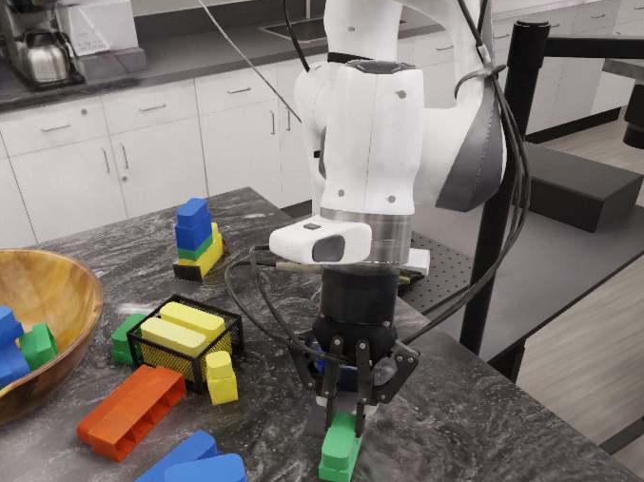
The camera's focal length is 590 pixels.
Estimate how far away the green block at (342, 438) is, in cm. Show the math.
Actual size ≈ 7.2 cm
Endpoints: (331, 480), (350, 413)
Size in pixels = √((350 − 331)² + (480 − 413)²) = 70 px
Depth = focal length × actual size ÷ size in pixels = 590 × 7.2 ÷ 70 = 60.7 cm
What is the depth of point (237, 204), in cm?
116.3
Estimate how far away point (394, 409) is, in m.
0.708
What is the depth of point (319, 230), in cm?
52.1
